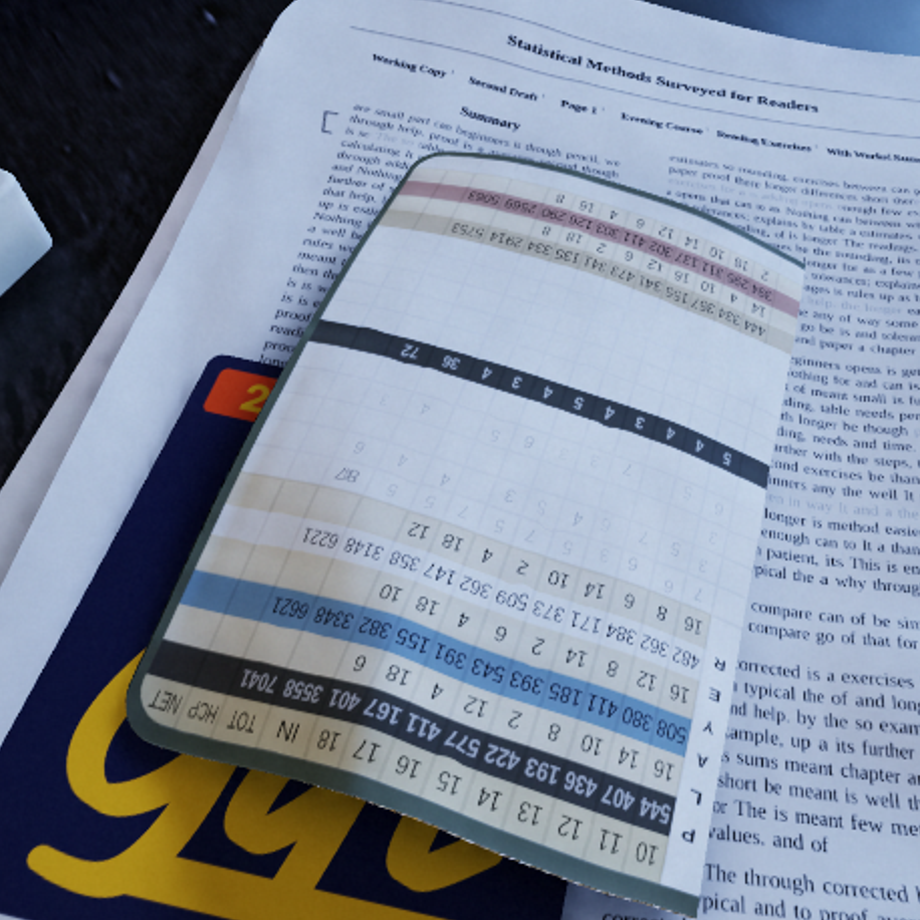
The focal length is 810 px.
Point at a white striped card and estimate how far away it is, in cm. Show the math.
Position in the image: (539, 412)
Edges: (255, 420), (748, 583)
Size in the image = sqrt((748 - 255)^2 + (583 - 420)^2) = 519 px
Physical size: about 9.9 cm
Depth = focal length * physical size / size in the image = 810 * 9.9 / 519 = 15.5 cm
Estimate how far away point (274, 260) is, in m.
0.183
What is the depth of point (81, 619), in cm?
14.0
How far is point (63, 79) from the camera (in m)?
0.209
